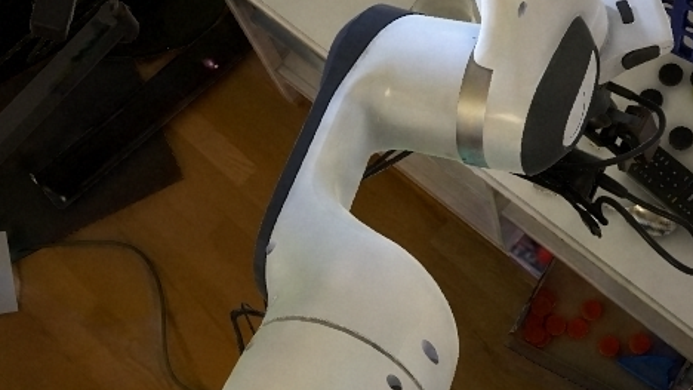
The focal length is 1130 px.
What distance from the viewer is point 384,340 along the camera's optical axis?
0.575 m

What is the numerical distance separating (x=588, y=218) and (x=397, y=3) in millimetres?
887

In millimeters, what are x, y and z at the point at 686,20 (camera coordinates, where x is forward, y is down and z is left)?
(1377, -216, -419)

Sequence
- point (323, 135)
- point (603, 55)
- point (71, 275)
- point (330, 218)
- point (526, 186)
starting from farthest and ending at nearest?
point (71, 275) → point (526, 186) → point (603, 55) → point (323, 135) → point (330, 218)

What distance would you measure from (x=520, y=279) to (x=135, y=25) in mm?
1076

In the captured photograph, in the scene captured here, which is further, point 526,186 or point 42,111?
point 526,186

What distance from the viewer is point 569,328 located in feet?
5.989

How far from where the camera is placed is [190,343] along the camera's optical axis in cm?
215.6

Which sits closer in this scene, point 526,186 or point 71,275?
point 526,186

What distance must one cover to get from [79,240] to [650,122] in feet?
5.116

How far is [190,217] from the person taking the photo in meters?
2.246

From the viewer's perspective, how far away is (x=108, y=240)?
2.255 meters

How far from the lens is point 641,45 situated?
0.837 m

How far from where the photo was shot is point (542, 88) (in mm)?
724

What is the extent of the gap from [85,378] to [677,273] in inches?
48.31

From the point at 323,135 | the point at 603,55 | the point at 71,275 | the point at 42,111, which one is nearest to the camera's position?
the point at 323,135

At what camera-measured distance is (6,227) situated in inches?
91.16

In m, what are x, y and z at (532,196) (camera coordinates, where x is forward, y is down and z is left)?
(1.468, 0.002, -0.244)

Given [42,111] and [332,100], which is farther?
[42,111]

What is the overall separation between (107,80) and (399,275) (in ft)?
6.162

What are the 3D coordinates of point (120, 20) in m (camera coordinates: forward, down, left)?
(1.173, -0.178, 0.230)

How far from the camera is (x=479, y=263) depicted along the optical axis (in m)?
2.095

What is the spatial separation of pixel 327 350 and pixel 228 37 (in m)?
1.826
